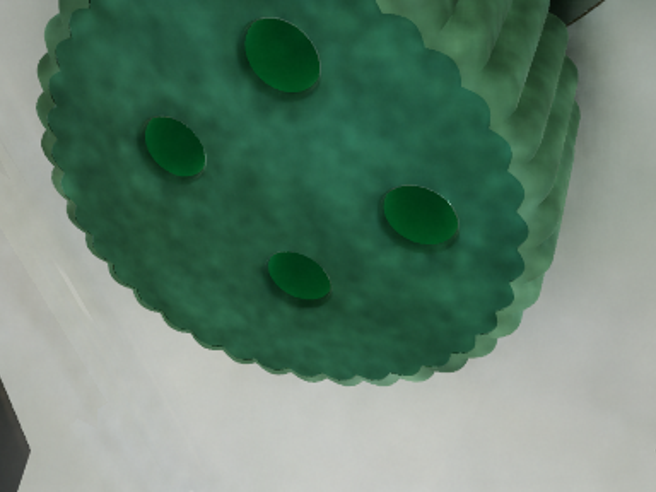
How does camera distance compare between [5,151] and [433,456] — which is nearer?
[5,151]

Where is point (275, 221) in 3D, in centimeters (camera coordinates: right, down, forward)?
(-0.9, -0.4, 15.1)

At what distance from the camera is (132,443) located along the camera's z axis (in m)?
0.279

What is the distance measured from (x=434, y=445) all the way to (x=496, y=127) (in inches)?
5.58

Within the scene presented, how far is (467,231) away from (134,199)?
0.064 meters

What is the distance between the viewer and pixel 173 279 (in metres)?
0.171

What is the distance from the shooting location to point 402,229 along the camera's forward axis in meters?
0.146

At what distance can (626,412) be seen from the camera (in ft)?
0.680

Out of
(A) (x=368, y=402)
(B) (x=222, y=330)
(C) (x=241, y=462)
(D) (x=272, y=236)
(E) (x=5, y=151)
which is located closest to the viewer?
(D) (x=272, y=236)

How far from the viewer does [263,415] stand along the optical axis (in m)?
0.264

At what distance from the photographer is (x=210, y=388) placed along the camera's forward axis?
0.862ft

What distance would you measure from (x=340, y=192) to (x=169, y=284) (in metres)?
0.049

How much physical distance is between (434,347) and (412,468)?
0.109 meters

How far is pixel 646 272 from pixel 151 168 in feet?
0.348

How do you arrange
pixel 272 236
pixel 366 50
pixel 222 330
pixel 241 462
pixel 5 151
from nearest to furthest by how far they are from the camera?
pixel 366 50 < pixel 272 236 < pixel 222 330 < pixel 5 151 < pixel 241 462

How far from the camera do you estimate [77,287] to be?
0.241m

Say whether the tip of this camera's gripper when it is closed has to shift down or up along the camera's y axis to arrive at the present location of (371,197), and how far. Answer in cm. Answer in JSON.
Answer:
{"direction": "up", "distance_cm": 1.9}

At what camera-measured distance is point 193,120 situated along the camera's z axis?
0.468ft

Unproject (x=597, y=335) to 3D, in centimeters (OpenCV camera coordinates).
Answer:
(6.3, 2.1, 19.5)

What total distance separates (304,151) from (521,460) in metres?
0.134

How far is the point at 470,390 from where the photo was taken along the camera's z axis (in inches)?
8.77

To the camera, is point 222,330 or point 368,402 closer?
point 222,330

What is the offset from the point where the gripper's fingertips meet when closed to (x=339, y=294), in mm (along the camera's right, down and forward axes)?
(0, -2, 39)

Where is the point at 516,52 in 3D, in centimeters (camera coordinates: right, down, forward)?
(2.8, -2.9, 12.5)

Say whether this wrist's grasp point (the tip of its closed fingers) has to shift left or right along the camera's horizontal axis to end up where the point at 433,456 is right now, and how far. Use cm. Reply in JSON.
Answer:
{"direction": "right", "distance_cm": 2.9}

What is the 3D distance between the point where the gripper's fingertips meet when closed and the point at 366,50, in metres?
0.040

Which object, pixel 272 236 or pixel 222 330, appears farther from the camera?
pixel 222 330
